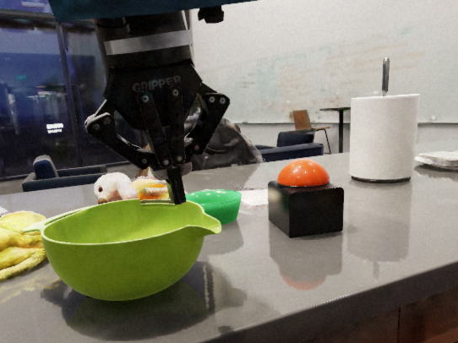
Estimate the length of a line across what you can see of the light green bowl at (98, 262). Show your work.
Physical span ~ 18.3 cm
Edges: (51, 266), (221, 228)
Apparent span = sqrt((221 - 51)**2 + (266 - 228)**2) = 174 px
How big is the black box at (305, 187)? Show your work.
Physical span ~ 12.9 cm
Edges: (305, 158), (305, 236)
Apparent span = 236 - 158 = 78 px
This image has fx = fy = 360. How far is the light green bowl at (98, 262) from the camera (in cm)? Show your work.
Distance from the camera = focal length * physical span / apparent span = 360 * 18.3 / 174 = 37.9 cm
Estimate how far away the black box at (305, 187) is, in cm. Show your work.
Distance from the camera = focal length * physical span / apparent span = 360 * 12.9 / 78 = 59.5 cm
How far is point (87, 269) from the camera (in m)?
0.35
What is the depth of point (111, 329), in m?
0.37
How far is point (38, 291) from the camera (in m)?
0.46
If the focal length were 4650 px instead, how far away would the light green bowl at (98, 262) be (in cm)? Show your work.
Distance from the camera = focal length * physical span / apparent span = 4650 * 18.3 / 174 = 489.1 cm
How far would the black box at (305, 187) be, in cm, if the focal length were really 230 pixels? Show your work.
Distance from the camera = focal length * physical span / apparent span = 230 * 12.9 / 78 = 38.0 cm
